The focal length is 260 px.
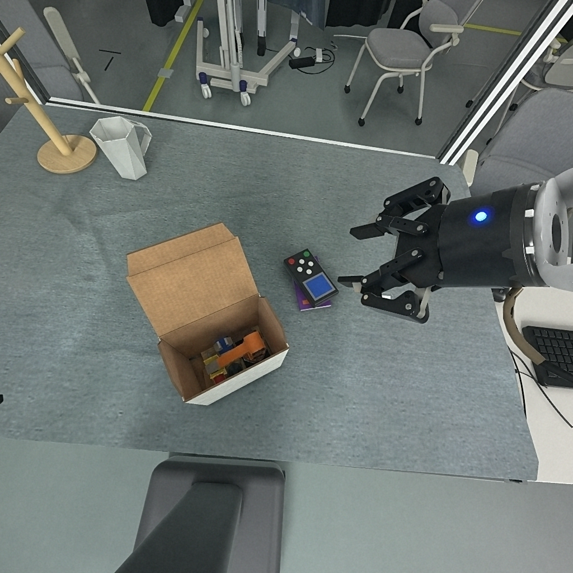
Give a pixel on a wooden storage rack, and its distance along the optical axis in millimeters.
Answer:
[76,154], 612 millimeters

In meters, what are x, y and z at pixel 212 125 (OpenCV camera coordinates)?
(-0.202, -0.442, 0.728)

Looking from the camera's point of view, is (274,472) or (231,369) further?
(274,472)

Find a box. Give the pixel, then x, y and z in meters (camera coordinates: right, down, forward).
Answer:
(179, 287), at (-0.127, 0.002, 0.315)

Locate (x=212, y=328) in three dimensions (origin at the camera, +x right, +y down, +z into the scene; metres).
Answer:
(-0.106, 0.060, 0.381)

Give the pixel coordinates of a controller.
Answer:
(315, 280)

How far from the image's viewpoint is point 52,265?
0.501m

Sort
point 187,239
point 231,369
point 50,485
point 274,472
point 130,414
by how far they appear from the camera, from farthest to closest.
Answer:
point 50,485 > point 274,472 > point 130,414 > point 231,369 > point 187,239

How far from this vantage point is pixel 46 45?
43.47 inches

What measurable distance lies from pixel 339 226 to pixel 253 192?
220 millimetres

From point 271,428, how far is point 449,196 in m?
0.398

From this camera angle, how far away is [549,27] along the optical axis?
48.1cm

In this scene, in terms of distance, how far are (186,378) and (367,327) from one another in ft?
1.089

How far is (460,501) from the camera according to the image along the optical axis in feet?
3.820

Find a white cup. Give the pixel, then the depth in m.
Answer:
(130,158), 0.556 m

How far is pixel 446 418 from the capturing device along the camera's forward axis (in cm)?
45.2

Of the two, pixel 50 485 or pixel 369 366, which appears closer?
pixel 369 366

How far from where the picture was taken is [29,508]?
3.348ft

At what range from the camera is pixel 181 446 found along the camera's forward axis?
0.399 m

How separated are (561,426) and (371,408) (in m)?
0.530

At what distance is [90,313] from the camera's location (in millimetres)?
470
